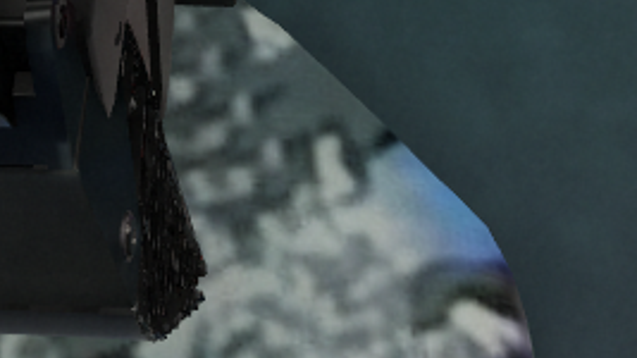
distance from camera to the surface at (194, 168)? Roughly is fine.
25 in
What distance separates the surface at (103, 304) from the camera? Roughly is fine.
21 in
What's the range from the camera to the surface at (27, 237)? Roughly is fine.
20 in
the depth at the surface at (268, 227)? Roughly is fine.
25 in
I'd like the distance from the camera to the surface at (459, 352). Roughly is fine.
25 in
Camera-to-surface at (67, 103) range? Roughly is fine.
20 in
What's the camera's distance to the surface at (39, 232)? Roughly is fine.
20 in
